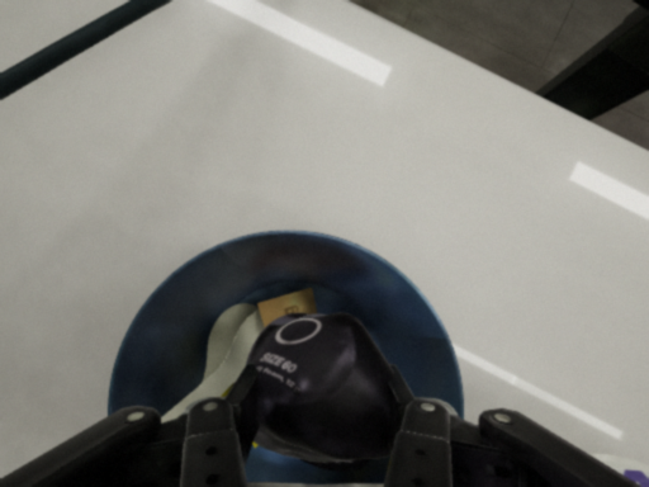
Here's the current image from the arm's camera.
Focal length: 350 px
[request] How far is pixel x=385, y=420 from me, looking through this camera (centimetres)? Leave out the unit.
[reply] 12.0
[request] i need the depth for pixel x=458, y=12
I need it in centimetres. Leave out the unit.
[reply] 113.5
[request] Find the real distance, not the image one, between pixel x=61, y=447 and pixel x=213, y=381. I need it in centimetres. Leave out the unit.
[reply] 11.8
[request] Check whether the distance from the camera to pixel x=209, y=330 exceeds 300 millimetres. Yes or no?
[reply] No.
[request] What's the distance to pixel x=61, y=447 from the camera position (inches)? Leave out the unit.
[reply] 3.2
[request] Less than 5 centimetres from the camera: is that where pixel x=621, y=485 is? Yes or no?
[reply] No.
